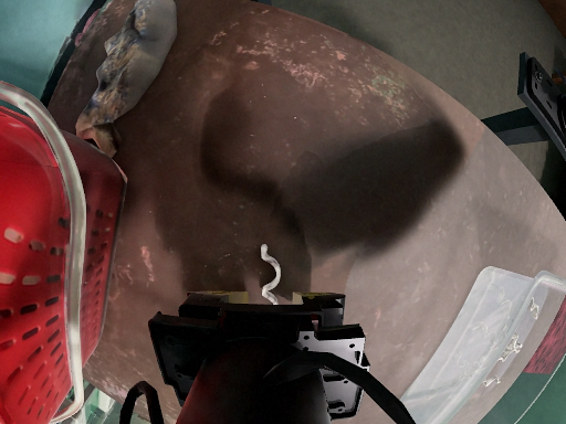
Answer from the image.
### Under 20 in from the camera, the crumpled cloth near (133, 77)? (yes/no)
Yes

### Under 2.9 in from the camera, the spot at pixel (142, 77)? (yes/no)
No

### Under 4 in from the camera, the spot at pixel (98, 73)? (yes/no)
No

